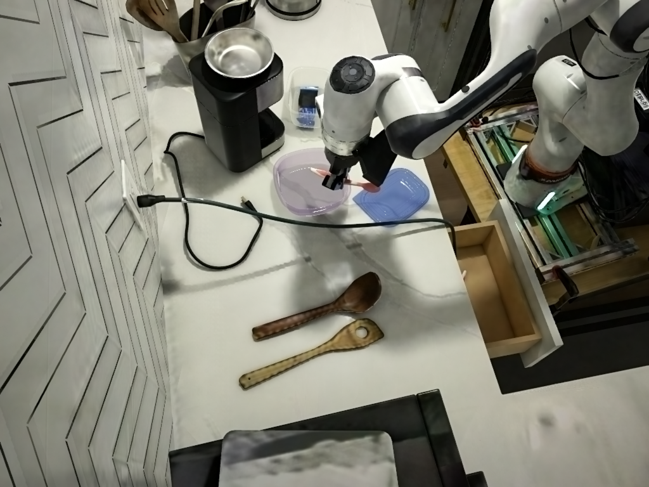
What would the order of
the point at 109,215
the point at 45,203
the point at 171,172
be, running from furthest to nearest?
the point at 171,172 → the point at 109,215 → the point at 45,203

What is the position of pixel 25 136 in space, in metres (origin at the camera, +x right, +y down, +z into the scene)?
(-0.288, -0.104, 0.545)

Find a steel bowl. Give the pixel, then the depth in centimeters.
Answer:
(234, 56), 114.6 centimeters

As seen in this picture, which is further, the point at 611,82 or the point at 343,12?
the point at 343,12

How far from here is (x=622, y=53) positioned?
1.020 meters

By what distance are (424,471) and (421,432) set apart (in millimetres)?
48

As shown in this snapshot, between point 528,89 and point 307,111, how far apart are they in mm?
1414

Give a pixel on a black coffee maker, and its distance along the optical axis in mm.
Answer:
(241, 141), 1220 mm

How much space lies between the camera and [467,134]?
1.605m

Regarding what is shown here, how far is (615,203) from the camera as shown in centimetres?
144.4

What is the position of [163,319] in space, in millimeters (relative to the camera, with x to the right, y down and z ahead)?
(-324, 153, 1140)

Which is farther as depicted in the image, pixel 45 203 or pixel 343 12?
pixel 343 12

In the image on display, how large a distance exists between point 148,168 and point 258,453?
755mm

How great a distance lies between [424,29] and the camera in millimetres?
2064

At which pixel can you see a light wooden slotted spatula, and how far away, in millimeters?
(374,333), 1154 millimeters

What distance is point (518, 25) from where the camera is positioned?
2.791 feet

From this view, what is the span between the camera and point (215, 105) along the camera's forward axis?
44.23 inches

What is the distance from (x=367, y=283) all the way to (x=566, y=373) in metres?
1.262

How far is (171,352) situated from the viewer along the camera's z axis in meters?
1.123

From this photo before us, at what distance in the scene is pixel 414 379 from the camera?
112.0 centimetres
